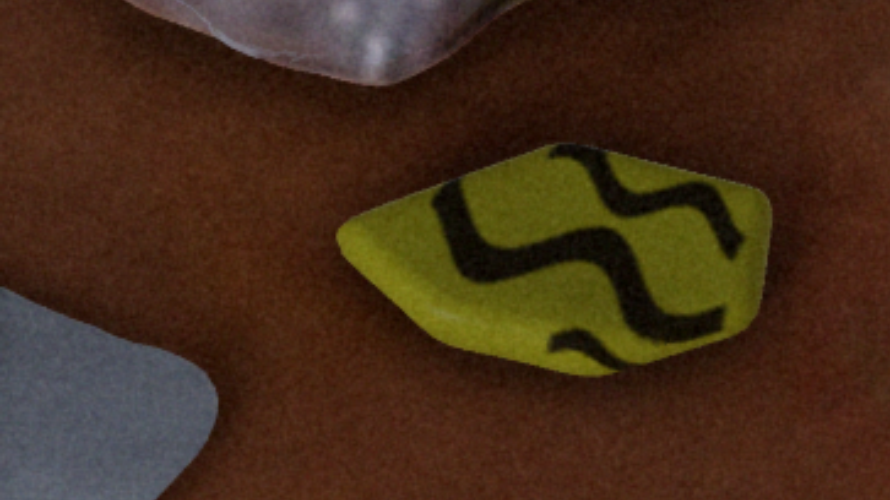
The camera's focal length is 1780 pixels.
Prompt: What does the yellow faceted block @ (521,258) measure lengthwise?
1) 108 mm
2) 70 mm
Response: 2) 70 mm

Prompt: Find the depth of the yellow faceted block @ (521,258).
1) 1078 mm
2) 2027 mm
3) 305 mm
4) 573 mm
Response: 3) 305 mm

